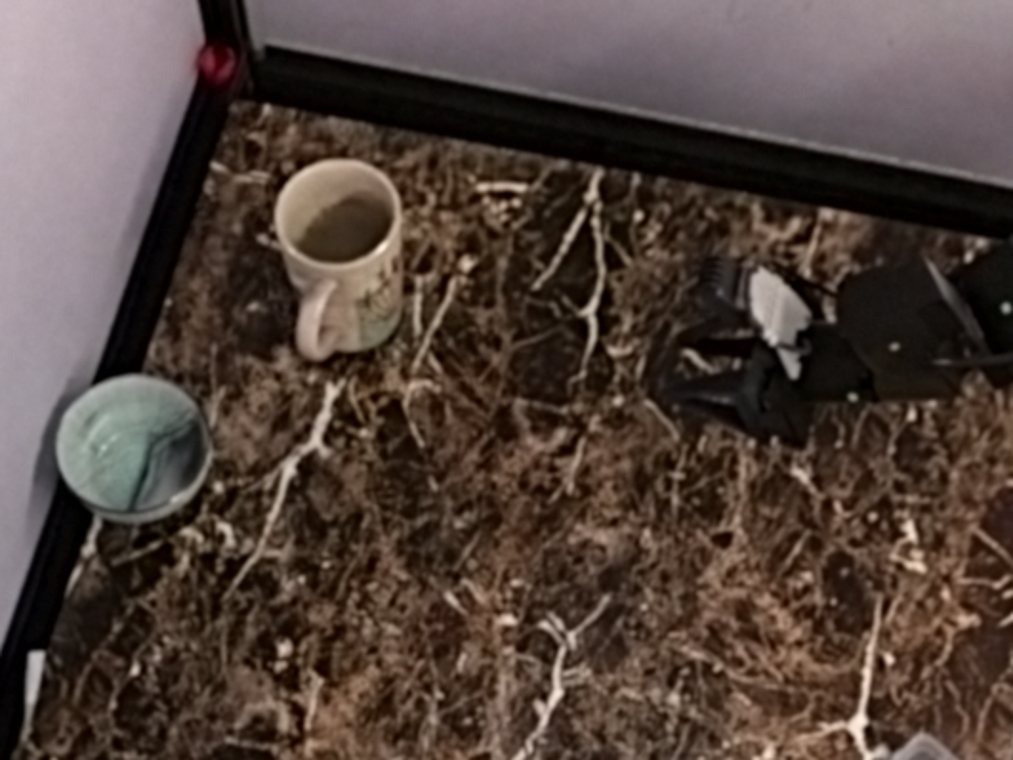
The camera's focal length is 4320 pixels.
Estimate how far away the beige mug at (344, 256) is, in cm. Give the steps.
Physical size: about 8.5 cm
Opposite edges: (286, 267), (400, 246)
Size in pixels = sqrt((400 - 286)^2 + (267 - 246)^2) = 116 px
Distance from the camera = focal length * physical size / size in pixels = 4320 * 8.5 / 116 = 316.6 cm
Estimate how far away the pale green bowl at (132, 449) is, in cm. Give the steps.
Physical size: about 11.5 cm
Opposite edges: (55, 448), (211, 448)
Size in pixels = 211 - 55 = 156 px
Distance from the camera = focal length * physical size / size in pixels = 4320 * 11.5 / 156 = 318.5 cm
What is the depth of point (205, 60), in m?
3.378
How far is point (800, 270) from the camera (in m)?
3.261
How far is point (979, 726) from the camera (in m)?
3.100
